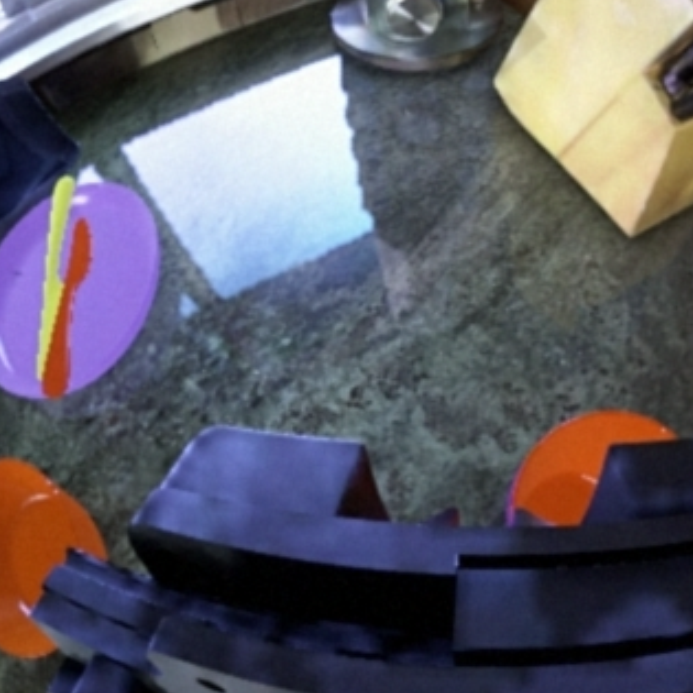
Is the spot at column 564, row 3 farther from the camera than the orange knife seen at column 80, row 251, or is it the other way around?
orange knife seen at column 80, row 251
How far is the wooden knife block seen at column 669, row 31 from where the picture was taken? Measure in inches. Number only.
7.2
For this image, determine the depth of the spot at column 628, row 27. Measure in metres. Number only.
0.207
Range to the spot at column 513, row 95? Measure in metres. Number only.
0.359
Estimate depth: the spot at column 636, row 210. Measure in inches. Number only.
11.5
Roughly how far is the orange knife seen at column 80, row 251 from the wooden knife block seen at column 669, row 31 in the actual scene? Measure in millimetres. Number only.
435
